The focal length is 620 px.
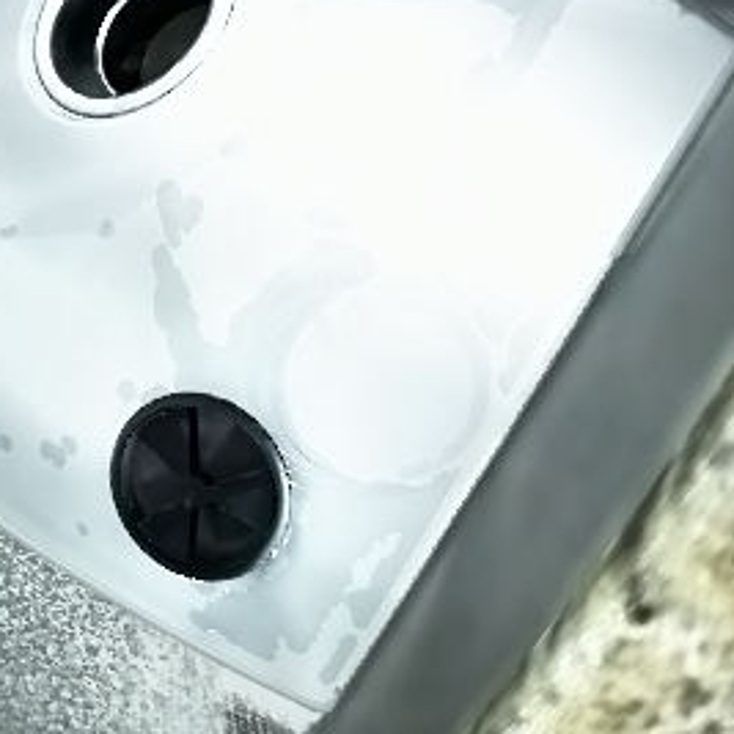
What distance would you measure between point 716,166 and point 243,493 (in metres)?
0.22

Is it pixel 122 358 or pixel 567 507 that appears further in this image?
pixel 122 358

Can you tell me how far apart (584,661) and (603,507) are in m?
0.04

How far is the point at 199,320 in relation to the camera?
26.9 cm

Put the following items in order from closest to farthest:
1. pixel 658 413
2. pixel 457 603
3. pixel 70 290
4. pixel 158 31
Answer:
pixel 658 413 < pixel 457 603 < pixel 70 290 < pixel 158 31

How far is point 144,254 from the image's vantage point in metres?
0.27

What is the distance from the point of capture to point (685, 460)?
103mm

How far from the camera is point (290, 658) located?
28.7cm

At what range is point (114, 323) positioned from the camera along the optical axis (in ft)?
0.90

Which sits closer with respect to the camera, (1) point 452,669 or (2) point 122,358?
(1) point 452,669

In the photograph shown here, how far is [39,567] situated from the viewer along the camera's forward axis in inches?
11.31

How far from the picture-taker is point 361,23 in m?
0.24

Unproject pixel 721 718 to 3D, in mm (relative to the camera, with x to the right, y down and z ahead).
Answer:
(78, 75, 104)

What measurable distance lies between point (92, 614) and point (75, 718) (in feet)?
0.22

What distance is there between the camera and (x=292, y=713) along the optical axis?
0.913 feet

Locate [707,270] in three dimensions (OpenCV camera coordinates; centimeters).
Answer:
(8.4, -2.8, 13.9)

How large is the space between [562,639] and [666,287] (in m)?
0.10

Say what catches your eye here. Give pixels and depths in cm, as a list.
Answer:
- black sink stopper (218, 523): 27.7 cm
